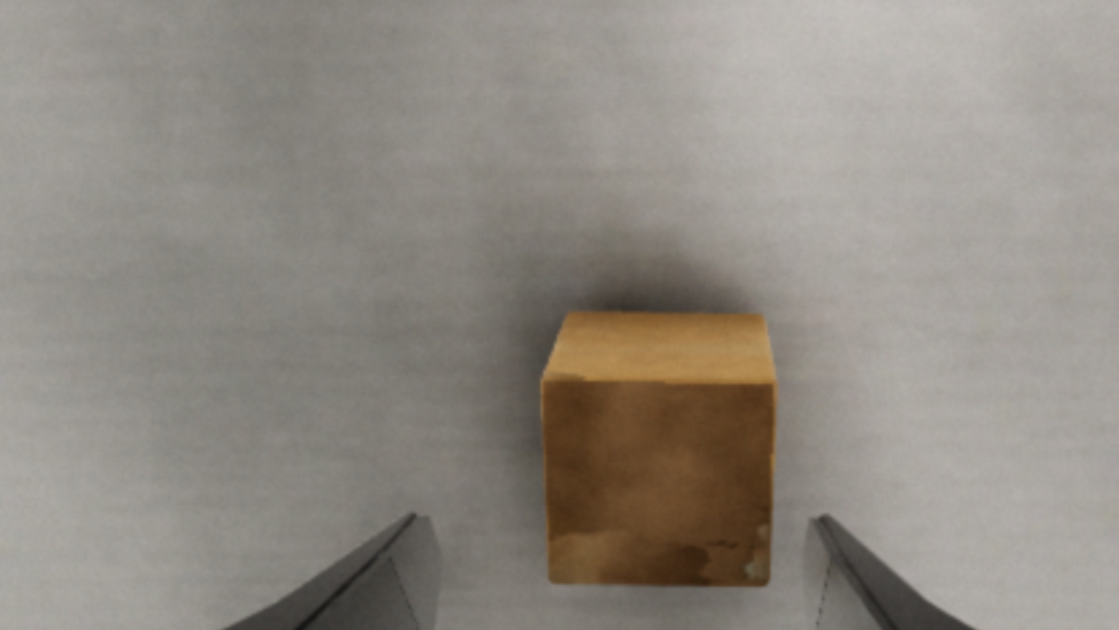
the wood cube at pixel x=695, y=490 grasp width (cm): 2.9
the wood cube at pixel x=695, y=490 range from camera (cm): 14.0
